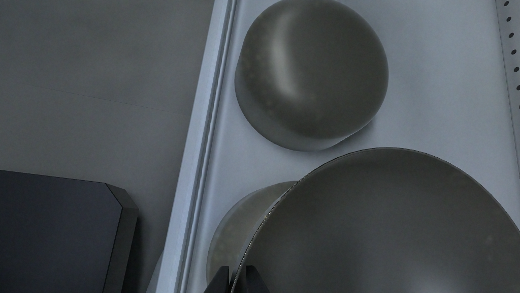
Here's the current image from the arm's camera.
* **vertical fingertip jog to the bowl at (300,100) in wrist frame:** up by 51 millimeters
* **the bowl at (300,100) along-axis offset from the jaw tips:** 108 millimeters
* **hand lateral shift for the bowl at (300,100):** right by 44 millimeters
